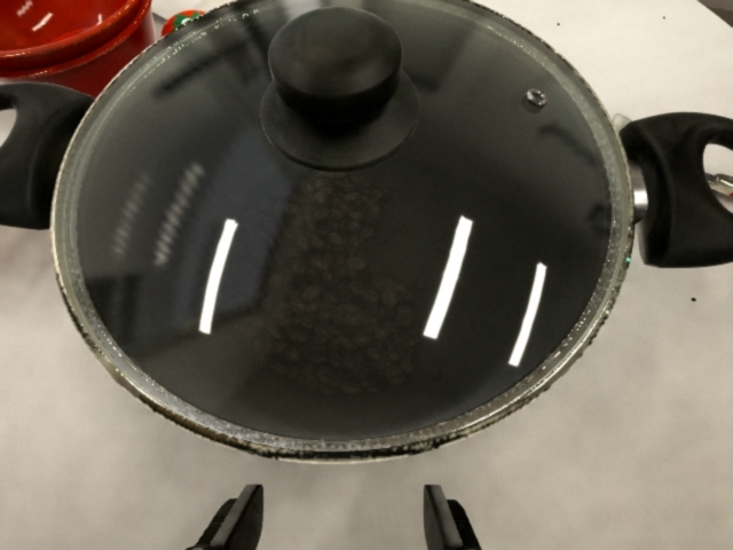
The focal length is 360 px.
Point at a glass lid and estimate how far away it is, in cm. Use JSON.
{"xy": [317, 250], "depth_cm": 11.7}
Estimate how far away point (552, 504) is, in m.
0.200
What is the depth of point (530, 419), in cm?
21.7
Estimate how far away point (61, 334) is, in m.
0.240
